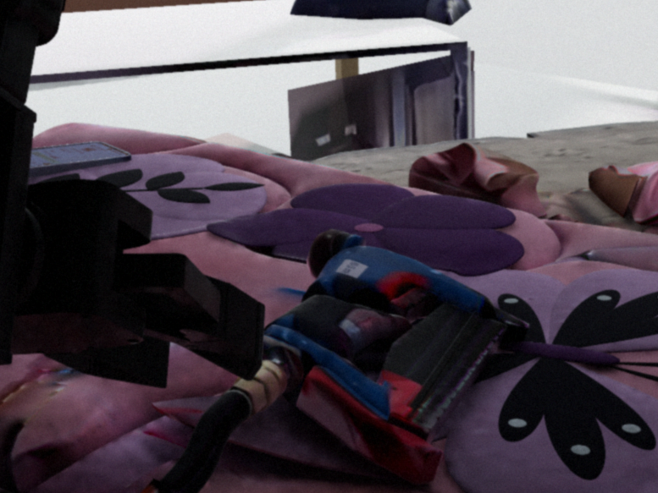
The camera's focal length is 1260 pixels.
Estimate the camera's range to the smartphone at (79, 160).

approx. 128.8cm

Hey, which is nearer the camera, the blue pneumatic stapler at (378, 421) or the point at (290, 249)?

the blue pneumatic stapler at (378, 421)

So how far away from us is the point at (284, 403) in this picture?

approx. 72.8cm

